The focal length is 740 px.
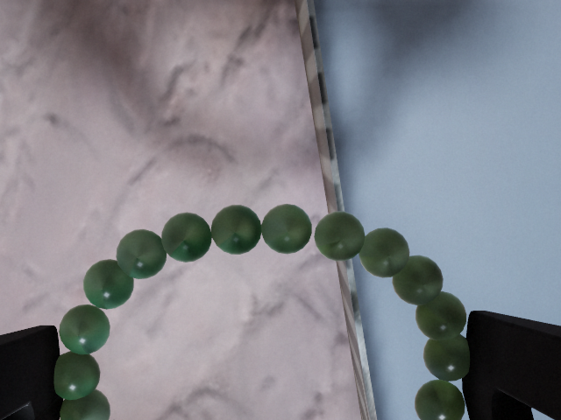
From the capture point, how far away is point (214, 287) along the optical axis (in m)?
0.187

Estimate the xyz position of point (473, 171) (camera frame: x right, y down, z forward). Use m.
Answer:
(0.048, -0.009, 0.184)

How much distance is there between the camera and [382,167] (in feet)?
0.601

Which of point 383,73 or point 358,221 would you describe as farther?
point 383,73

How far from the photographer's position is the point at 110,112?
7.16 inches

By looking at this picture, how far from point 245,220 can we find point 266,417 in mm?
94

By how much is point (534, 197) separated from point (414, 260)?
0.268 ft

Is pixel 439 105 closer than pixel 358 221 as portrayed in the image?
No

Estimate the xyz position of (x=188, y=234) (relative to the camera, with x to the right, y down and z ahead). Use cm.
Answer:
(-1.4, 0.4, 11.3)

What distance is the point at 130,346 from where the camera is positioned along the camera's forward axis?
18.8 cm

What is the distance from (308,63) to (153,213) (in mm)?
54

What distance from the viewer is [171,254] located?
11.4 centimetres

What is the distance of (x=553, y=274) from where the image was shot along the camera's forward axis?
187mm

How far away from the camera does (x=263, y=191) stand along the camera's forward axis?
7.28 inches

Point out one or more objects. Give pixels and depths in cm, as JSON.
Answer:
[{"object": "green bead bracelet", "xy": [244, 235], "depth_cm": 11.3}]

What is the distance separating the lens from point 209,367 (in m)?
0.189

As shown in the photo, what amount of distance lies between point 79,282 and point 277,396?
0.059 meters
